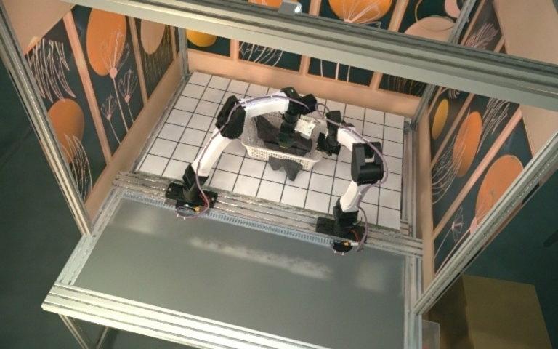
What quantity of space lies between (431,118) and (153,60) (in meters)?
1.265

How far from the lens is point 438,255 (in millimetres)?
1519

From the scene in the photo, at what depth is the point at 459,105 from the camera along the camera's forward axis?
65.11 inches

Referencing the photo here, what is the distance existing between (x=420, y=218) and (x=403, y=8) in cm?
87.8

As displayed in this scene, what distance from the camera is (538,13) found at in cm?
117.1

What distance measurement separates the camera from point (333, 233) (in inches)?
66.75

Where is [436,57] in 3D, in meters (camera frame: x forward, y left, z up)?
(0.780, -0.280, 0.209)

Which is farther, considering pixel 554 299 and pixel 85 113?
pixel 554 299

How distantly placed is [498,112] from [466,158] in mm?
217

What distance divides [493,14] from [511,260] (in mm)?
1699

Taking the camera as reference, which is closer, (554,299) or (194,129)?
(194,129)

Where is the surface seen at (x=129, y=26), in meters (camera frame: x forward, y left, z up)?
(1.607, 0.548, 0.542)

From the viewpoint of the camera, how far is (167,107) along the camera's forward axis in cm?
214.8

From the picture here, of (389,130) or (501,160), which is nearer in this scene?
(501,160)

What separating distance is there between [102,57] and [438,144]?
1.323m

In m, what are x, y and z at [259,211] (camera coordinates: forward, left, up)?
(1.748, 0.080, -0.149)

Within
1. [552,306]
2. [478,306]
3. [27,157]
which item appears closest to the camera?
[478,306]

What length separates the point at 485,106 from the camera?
1.396 meters

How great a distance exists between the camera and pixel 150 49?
72.09 inches

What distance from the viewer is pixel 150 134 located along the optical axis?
6.591 ft

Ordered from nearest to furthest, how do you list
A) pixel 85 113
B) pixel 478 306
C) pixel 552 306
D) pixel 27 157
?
pixel 85 113
pixel 478 306
pixel 552 306
pixel 27 157

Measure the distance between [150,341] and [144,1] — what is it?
1771mm

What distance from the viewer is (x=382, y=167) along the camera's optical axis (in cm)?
140.2
